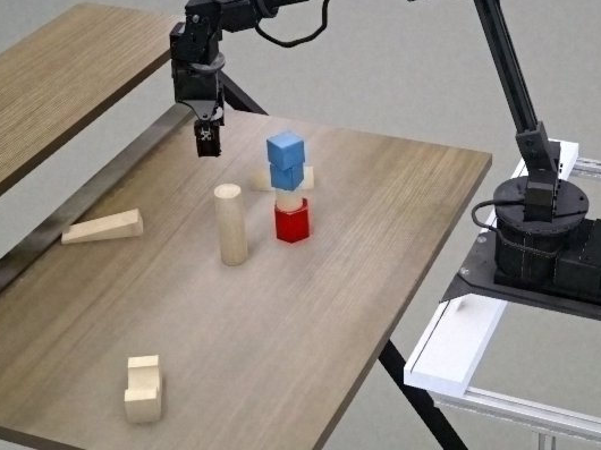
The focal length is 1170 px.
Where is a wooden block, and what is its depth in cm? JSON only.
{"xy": [104, 225], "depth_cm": 135.0}
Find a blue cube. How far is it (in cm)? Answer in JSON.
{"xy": [288, 150], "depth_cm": 127.3}
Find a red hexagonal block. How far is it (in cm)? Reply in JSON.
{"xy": [291, 225], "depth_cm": 131.7}
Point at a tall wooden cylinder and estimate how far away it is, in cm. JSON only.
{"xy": [231, 242], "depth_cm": 127.7}
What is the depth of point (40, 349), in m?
1.18
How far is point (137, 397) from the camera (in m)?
1.07
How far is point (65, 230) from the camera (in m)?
1.36
